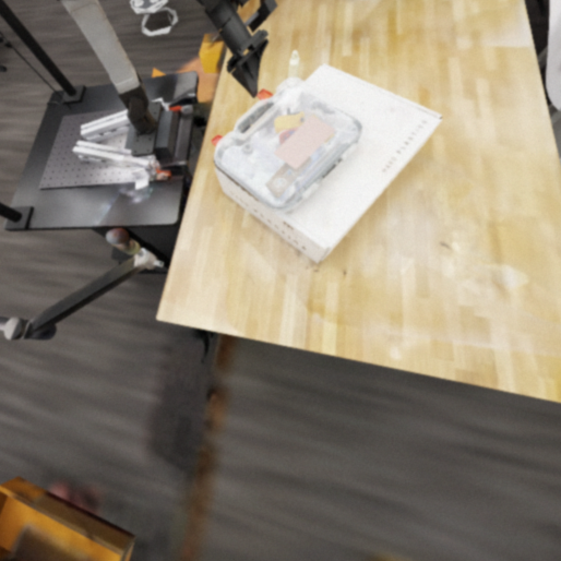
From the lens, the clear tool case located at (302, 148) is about 0.522 meters away.
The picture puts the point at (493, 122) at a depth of 0.755 meters.
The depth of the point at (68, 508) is 1.027 meters.
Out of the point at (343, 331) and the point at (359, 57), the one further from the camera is the point at (359, 57).
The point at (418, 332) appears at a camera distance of 0.644 meters.
